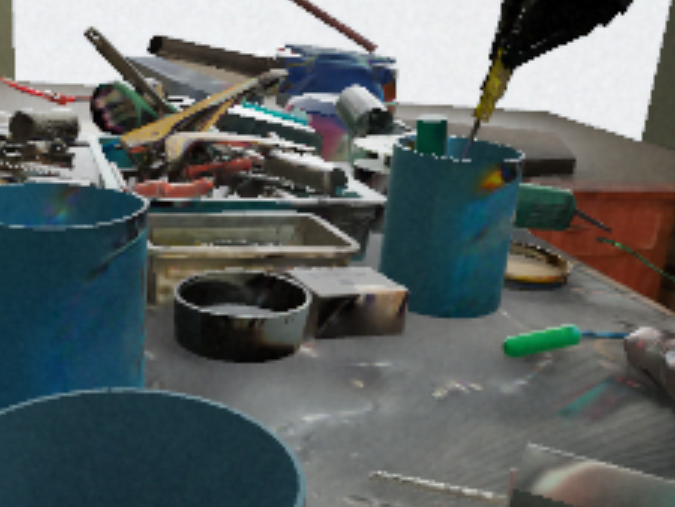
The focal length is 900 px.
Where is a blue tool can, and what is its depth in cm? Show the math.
Pixel: (478, 196)
Endpoints: (384, 216), (509, 237)
Size in pixels = √((509 - 384)² + (237 - 216)²) = 127 px
Real size ≈ 10.3 cm
Distance = focal length × real size / size in pixels = 900 × 10.3 / 127 = 73.0 cm
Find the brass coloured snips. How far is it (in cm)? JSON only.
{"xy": [178, 133], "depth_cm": 97.0}
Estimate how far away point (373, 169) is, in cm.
94.1
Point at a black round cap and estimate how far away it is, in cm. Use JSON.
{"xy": [241, 304], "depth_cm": 69.6}
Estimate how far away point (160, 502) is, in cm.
31.6
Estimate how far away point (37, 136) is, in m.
0.993
